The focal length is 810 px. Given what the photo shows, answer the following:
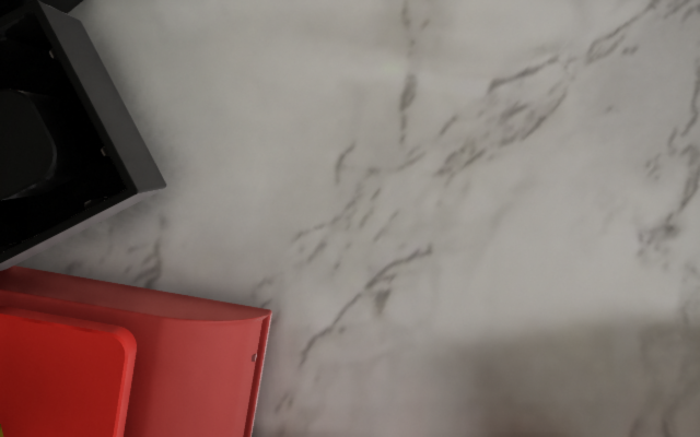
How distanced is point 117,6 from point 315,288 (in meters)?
0.06

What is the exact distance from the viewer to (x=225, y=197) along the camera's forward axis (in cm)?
14.3

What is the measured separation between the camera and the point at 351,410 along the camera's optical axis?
146mm

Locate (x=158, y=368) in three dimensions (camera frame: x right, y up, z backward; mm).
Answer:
(-30, -23, -126)

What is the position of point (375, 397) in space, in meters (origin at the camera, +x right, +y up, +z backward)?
(0.005, -0.032, -0.145)

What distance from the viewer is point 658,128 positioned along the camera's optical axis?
0.14 m

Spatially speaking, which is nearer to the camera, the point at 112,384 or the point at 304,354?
the point at 112,384

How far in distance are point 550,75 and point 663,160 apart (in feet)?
0.08

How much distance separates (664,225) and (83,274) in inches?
4.06

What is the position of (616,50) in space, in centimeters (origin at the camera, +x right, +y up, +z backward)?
(4.6, 2.9, -14.0)

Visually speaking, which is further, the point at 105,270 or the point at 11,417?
the point at 105,270

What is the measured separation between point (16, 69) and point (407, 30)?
0.217 ft

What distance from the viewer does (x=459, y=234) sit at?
0.14 metres

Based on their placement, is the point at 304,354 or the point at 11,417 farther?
the point at 304,354

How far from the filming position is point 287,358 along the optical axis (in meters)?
0.14

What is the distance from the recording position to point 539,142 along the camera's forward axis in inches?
5.56

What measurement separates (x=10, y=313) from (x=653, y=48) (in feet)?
0.37

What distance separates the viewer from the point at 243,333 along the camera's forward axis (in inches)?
5.30

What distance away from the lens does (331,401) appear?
0.15 m

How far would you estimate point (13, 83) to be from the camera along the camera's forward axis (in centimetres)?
13.5

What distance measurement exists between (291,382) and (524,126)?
0.06 metres
